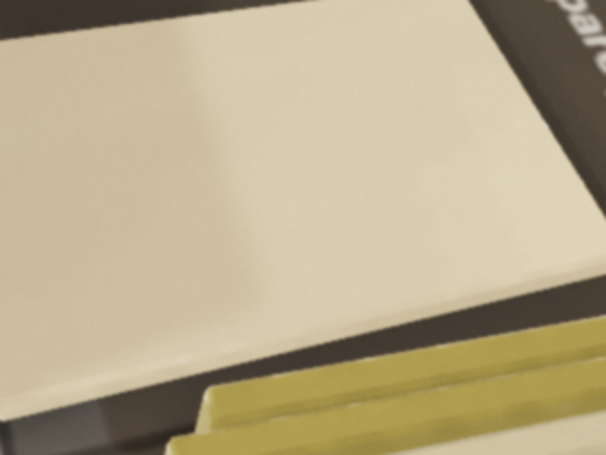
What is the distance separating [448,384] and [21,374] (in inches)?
1.97

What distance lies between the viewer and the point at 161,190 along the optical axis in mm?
161

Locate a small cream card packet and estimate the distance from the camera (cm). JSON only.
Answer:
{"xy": [131, 177], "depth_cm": 16.1}

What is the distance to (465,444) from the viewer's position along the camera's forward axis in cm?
13.6

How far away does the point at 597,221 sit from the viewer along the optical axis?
0.563ft

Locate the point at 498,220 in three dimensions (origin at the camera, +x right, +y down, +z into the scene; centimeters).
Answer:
(2.7, -0.1, 16.9)

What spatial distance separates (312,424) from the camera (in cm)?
13.4

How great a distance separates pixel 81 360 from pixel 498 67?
0.272ft

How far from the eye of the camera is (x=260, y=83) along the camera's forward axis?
17.6 centimetres

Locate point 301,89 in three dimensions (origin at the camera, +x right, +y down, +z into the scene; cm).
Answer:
(0.0, -2.0, 17.7)

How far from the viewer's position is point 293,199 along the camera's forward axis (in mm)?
164

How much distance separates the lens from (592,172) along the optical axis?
7.27 inches

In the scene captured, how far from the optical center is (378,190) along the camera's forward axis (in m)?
0.17
